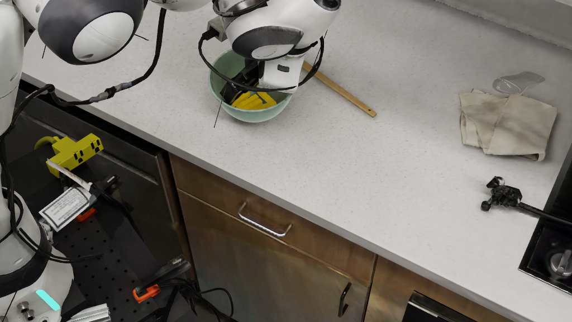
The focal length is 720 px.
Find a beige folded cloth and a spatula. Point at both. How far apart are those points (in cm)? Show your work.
Beige folded cloth: at (519, 121), depth ≈ 135.2 cm
Spatula: at (333, 86), depth ≈ 141.8 cm
Offset across the image ≈ 35.2 cm
Depth offset = 141.8 - 135.2 = 6.6 cm
Distance = √(offset across the image² + depth offset²) = √(35.2² + 6.6²) = 35.8 cm
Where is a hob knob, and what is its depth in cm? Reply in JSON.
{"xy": [559, 261], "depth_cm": 118.6}
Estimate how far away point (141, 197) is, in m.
1.61
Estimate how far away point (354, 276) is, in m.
1.40
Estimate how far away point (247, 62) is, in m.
1.25
